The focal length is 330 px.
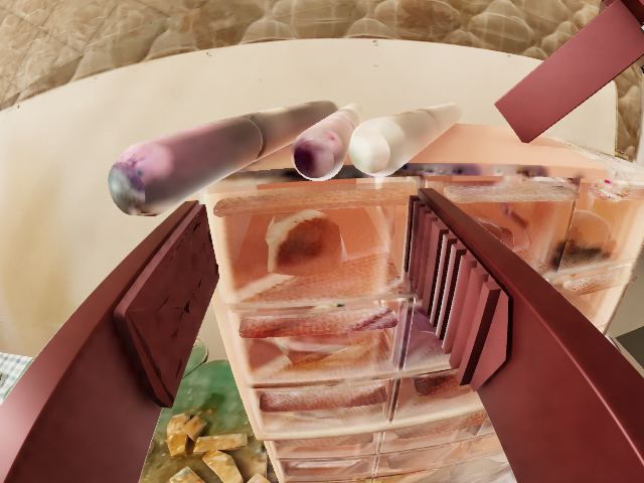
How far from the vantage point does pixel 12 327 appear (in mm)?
528

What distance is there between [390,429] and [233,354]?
0.268 ft

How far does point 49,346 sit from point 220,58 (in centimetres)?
46.8

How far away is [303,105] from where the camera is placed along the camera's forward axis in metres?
0.12

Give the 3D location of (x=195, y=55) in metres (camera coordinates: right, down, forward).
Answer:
(-0.179, -0.263, 0.394)

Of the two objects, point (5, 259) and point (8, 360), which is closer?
point (8, 360)

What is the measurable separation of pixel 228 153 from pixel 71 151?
0.55 m

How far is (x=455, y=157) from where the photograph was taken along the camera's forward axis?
0.08m

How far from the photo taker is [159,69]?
0.40 meters

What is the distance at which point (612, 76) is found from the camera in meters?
0.08

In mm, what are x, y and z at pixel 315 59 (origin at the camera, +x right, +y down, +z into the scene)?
(-9, -248, 406)

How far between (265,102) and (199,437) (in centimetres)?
40.4

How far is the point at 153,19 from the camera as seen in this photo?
0.38 metres

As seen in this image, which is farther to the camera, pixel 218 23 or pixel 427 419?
pixel 218 23

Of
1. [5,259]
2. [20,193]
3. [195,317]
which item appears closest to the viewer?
[195,317]

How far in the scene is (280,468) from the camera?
166 millimetres

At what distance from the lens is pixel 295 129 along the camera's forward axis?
0.10 meters

